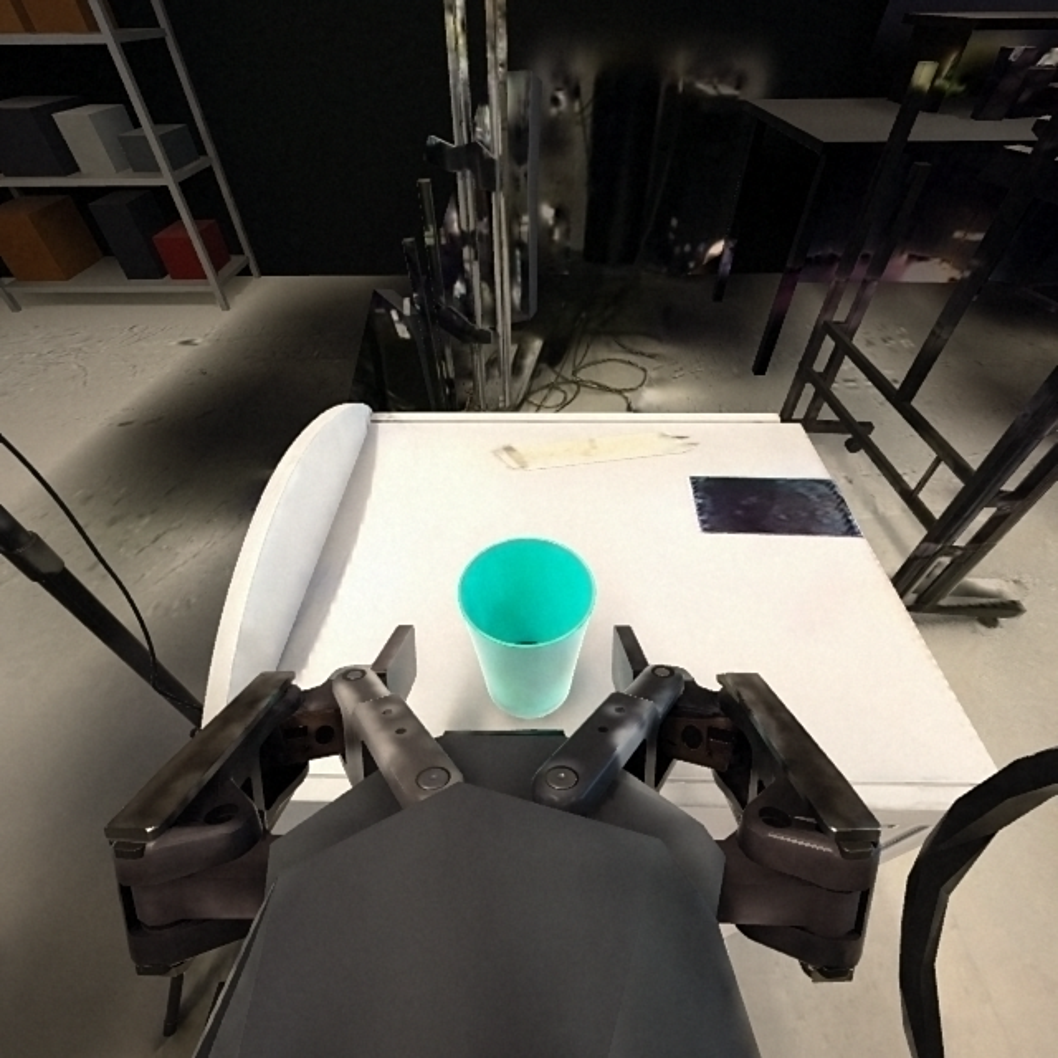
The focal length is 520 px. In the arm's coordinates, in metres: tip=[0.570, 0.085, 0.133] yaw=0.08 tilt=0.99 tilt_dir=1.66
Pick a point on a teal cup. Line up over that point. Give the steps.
Teal cup: pixel (541, 579)
Going straight down, the gripper lands at: (518, 683)
Error right in the picture: about 0.010 m
Error up in the picture: about 0.023 m
Picture right, in the arm's axes = (cos(yaw), sin(yaw)) = (cos(0.08), sin(0.08)) = (0.997, 0.080)
Picture up, in the arm's axes = (-sin(yaw), cos(yaw)) = (-0.080, 0.997)
Move = error right * picture right + error up * picture up = 0.010 * (0.997, 0.080) + 0.023 * (-0.080, 0.997) = (0.008, 0.024) m
New position = tip + move = (0.570, 0.085) + (0.008, 0.024) = (0.578, 0.109) m
Distance to move = sqrt(0.008^2 + 0.024^2) = 0.025 m
Lined up before moving (within 0.02 m)? 0.025 >= 0.02, so no
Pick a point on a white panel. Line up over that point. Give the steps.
White panel: pixel (265, 612)
Going straight down, the gripper lands at: (518, 683)
Error right in the picture: about -0.111 m
Error up in the picture: about 0.022 m
Picture right, in the arm's axes = (cos(yaw), sin(yaw)) = (cos(0.08), sin(0.08)) = (0.997, 0.080)
Picture up, in the arm's axes = (-sin(yaw), cos(yaw)) = (-0.080, 0.997)
Move = error right * picture right + error up * picture up = -0.111 * (0.997, 0.080) + 0.022 * (-0.080, 0.997) = (-0.112, 0.013) m
New position = tip + move = (0.570, 0.085) + (-0.112, 0.013) = (0.458, 0.098) m
Distance to move = sqrt((-0.112)^2 + 0.013^2) = 0.113 m
Lined up before moving (within 0.02 m)? 0.113 >= 0.02, so no
